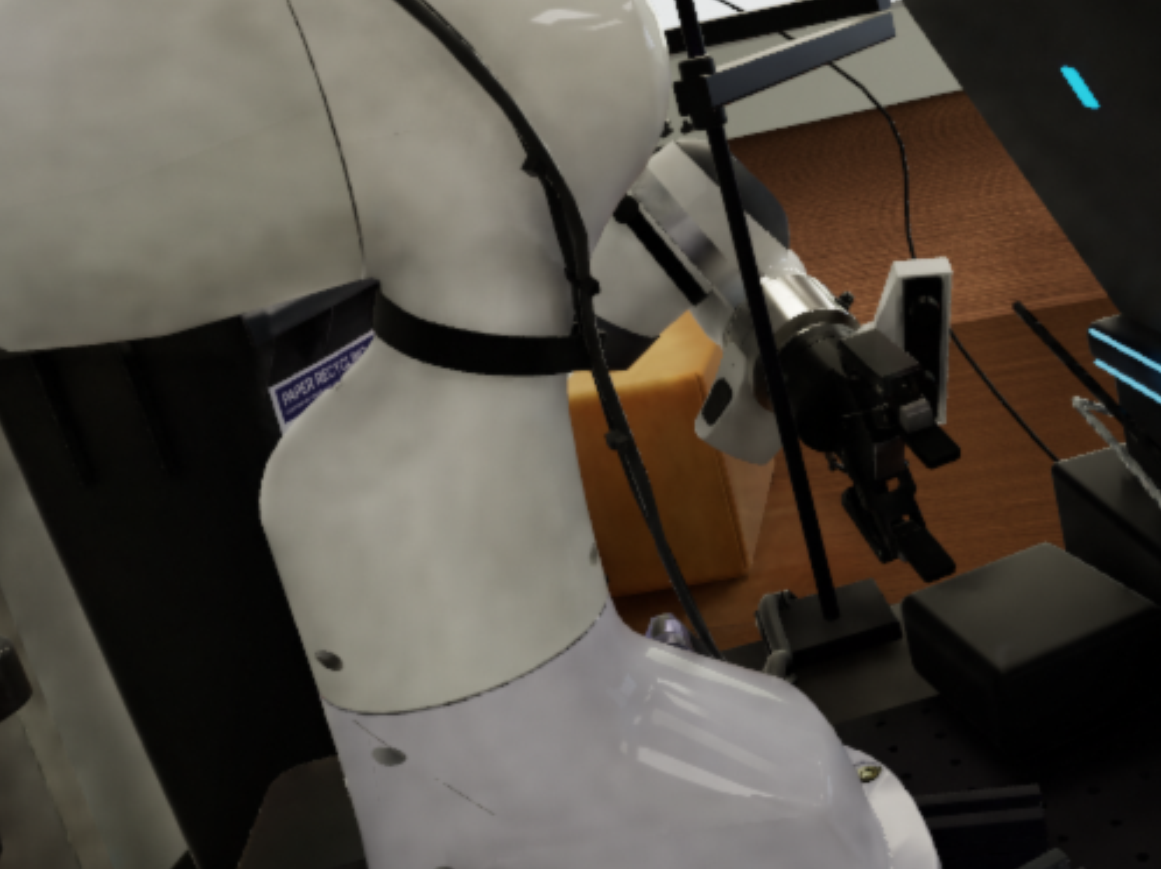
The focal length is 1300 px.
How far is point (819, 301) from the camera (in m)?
0.869
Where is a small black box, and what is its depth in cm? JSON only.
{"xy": [1052, 686], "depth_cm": 62.3}
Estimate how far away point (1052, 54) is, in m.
0.557
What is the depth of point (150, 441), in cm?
150.9
